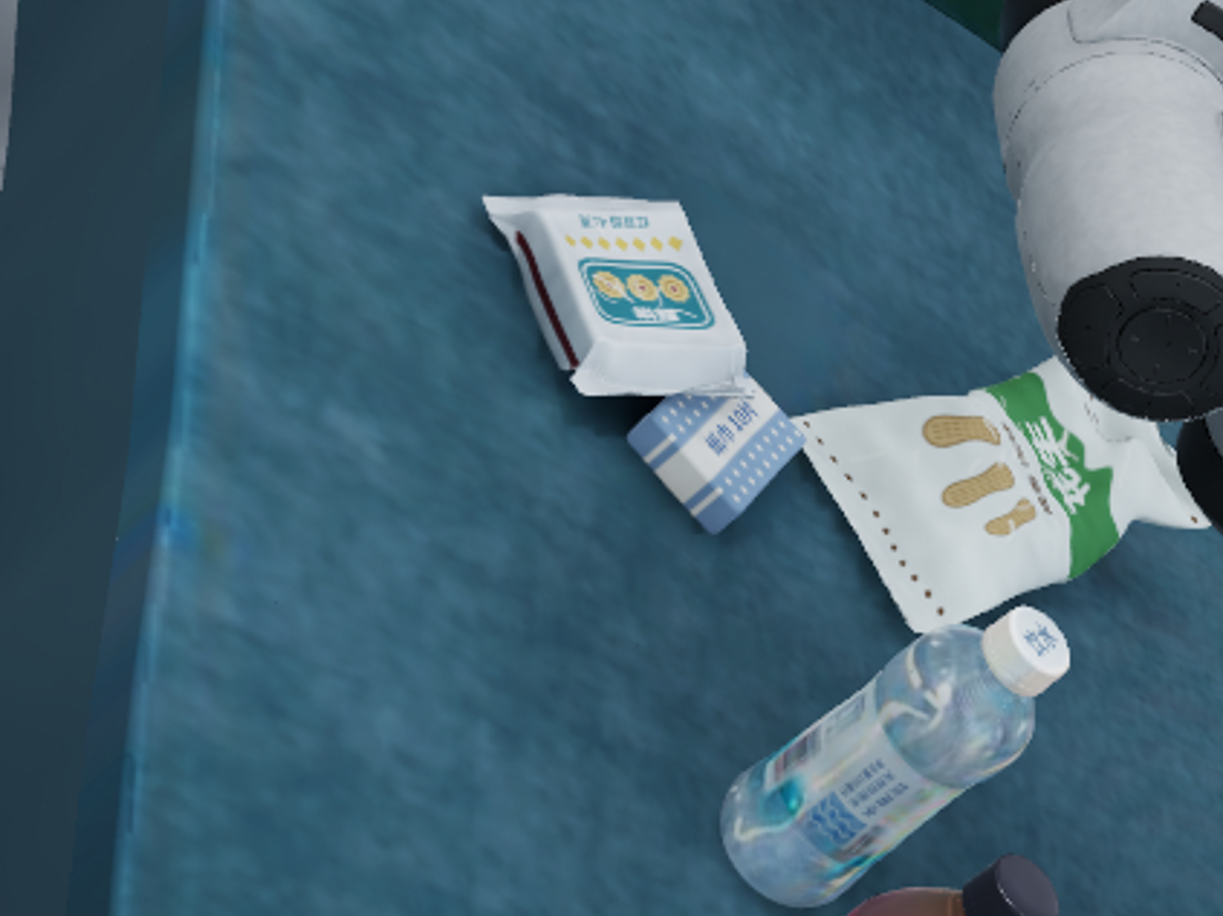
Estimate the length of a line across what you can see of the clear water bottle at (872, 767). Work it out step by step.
Actual size ≈ 5.4 cm
Opposite edges: (830, 712), (917, 826)
Apparent size = √((917 − 830)² + (826 − 712)²) = 143 px
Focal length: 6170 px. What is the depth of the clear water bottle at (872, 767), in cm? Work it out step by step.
Distance = focal length × actual size / apparent size = 6170 × 5.4 / 143 = 233.0 cm
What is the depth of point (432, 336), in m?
2.42
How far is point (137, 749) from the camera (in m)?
2.17
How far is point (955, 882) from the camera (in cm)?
245.1
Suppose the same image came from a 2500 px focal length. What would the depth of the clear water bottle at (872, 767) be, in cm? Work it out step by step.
Distance = focal length × actual size / apparent size = 2500 × 5.4 / 143 = 94.4 cm
